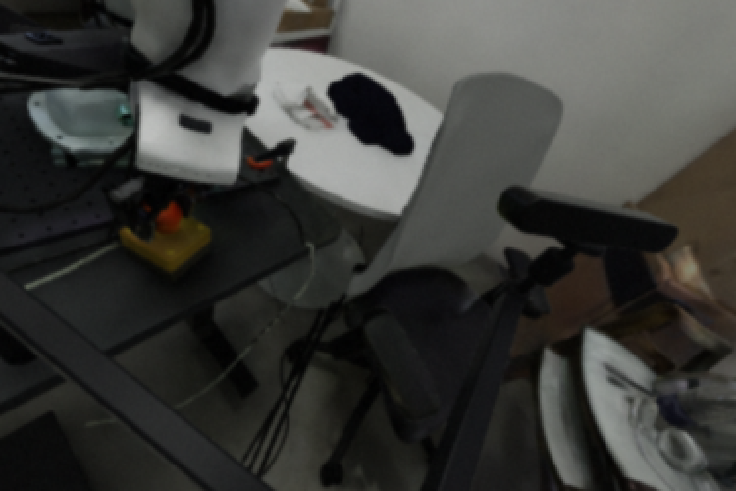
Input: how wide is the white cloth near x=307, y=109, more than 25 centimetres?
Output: Nope
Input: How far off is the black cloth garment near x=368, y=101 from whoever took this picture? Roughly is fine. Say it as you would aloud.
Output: One hundred four centimetres
